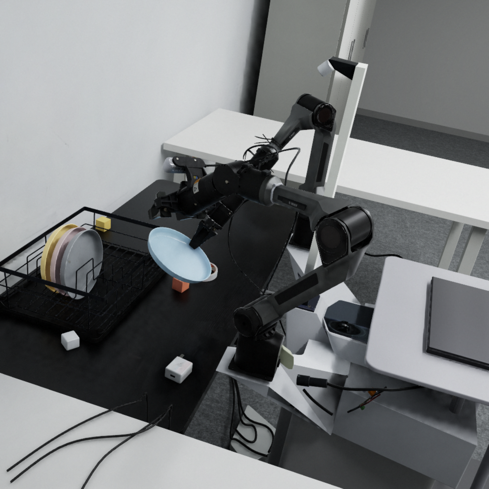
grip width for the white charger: 6 cm
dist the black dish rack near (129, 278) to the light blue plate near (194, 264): 25 cm
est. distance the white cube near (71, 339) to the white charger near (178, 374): 27 cm
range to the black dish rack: 161 cm
